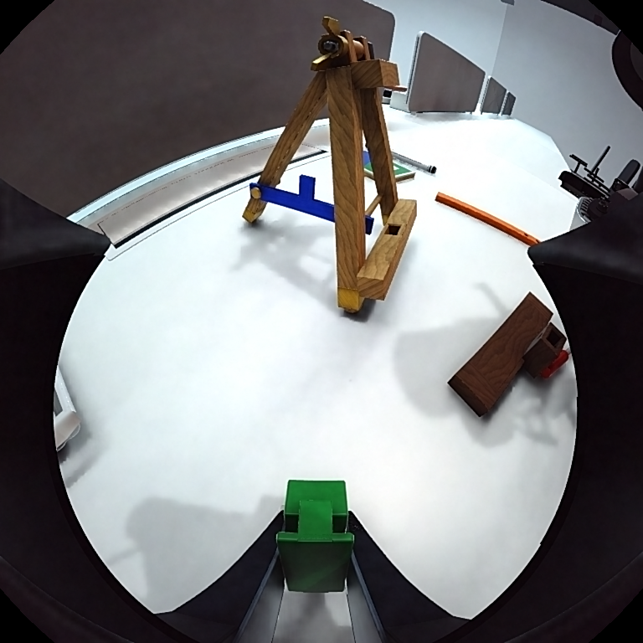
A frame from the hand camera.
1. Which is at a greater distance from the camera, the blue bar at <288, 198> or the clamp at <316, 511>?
blue bar
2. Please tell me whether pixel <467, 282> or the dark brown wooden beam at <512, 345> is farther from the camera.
pixel <467, 282>
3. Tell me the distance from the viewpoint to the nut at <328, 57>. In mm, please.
115
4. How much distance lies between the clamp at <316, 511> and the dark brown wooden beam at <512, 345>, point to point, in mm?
194
